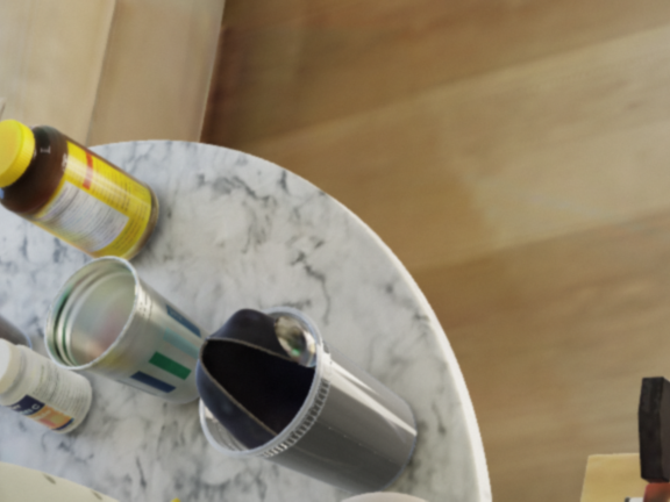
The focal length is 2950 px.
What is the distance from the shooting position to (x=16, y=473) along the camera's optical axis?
1.498 m

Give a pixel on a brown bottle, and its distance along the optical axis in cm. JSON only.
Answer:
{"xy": [59, 194], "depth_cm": 238.1}

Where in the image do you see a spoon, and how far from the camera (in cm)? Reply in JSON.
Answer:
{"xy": [293, 332], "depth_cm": 208.4}

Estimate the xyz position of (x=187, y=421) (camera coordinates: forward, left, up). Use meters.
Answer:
(2.340, 0.117, -0.135)

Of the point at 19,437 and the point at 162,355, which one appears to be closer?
the point at 162,355

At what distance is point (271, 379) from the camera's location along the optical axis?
85.28 inches

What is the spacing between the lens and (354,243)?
90.49 inches

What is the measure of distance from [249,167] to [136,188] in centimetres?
10.1

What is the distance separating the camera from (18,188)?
7.801 feet

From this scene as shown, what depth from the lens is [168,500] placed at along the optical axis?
2.318 metres

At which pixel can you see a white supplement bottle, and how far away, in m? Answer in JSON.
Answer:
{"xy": [28, 394], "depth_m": 2.376}

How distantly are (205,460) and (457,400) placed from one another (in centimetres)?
24.7

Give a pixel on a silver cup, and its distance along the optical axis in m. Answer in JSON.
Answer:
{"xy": [135, 342], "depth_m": 2.262}

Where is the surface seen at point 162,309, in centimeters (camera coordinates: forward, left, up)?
(228.3, 13.4, -4.6)

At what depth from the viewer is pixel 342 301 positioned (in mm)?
2281

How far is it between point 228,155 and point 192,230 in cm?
7.0

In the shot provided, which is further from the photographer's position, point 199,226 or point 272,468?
point 199,226

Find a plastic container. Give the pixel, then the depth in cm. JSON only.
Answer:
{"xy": [342, 414], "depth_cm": 210.1}

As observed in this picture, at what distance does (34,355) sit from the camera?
2.384 m

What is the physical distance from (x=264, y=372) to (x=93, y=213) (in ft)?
1.022

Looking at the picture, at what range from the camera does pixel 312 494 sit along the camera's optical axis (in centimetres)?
221.9
